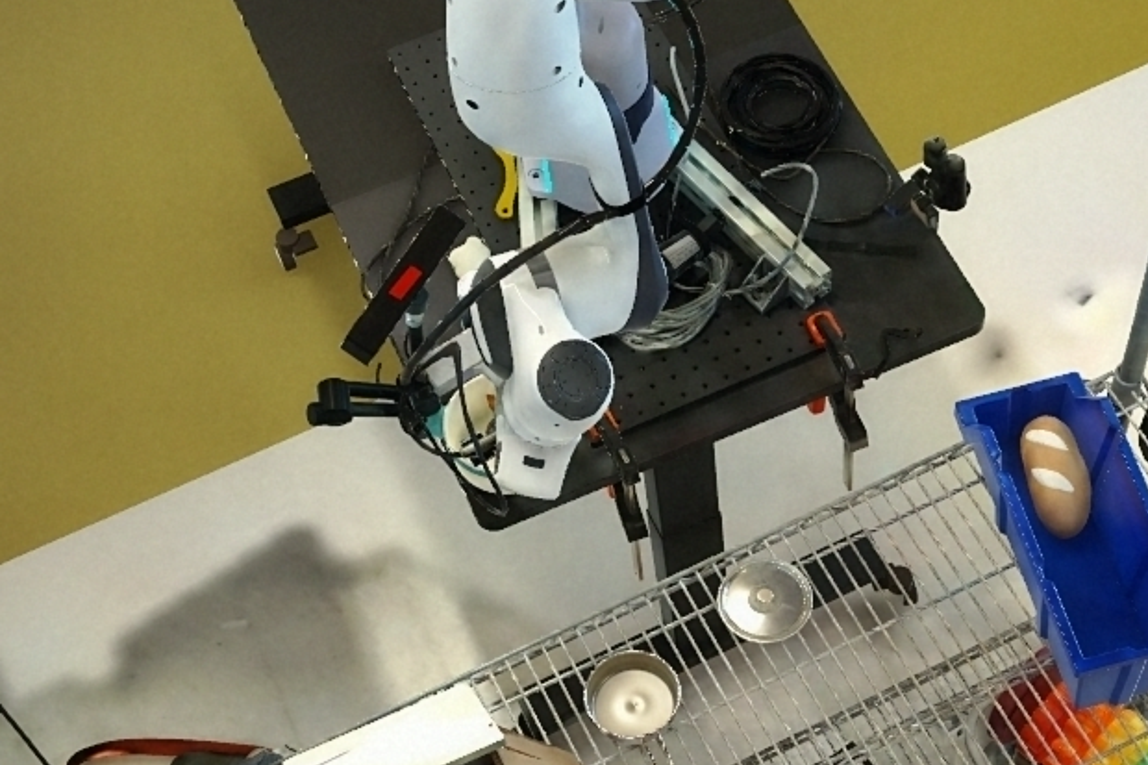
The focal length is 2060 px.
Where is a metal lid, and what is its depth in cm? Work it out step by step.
Position in the image: (748, 591)
Endpoints: (717, 600), (812, 600)
Size in the image = 812 − 717 = 95 px
Actual size ≈ 9.9 cm
Distance from the camera = focal length × actual size / size in the image = 2060 × 9.9 / 95 = 214.7 cm
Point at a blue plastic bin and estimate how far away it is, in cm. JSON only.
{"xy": [1111, 621], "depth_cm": 210.9}
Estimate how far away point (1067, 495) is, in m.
2.12
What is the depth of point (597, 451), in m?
2.19
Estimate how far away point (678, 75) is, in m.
2.41
